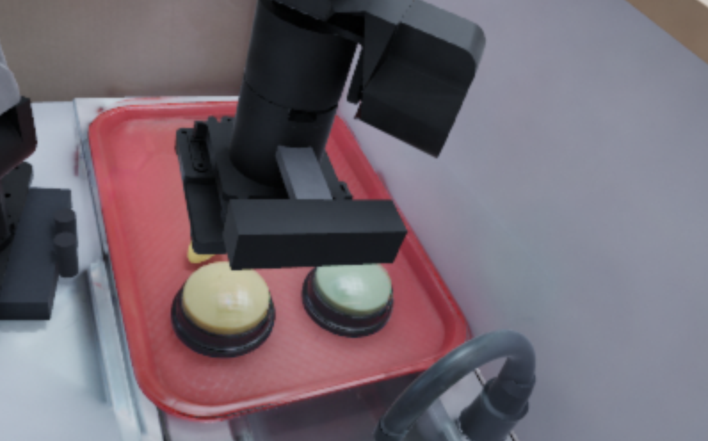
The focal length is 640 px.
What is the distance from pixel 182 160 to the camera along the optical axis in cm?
40.3

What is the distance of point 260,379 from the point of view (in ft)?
1.746

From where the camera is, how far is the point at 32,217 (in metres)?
0.593

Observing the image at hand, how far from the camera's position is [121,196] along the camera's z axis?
64.7 cm

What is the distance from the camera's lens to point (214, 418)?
1.583 feet

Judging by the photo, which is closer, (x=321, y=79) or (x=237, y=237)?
(x=237, y=237)

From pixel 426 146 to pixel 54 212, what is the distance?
41.5cm

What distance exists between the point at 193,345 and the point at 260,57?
285 mm

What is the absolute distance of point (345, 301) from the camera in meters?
0.570

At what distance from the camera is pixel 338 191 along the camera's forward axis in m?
0.397

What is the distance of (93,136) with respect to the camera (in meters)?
0.680

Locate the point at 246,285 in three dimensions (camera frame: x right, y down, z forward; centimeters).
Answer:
(-9.2, 5.6, 55.1)

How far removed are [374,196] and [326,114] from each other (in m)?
0.373

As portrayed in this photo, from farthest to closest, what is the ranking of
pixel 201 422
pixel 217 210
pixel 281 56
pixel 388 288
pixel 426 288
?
pixel 426 288
pixel 388 288
pixel 201 422
pixel 217 210
pixel 281 56

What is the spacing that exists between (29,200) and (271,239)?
0.399m

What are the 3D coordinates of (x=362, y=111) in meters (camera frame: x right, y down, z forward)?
(0.004, -0.057, 0.334)

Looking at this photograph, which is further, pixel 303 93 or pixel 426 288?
pixel 426 288
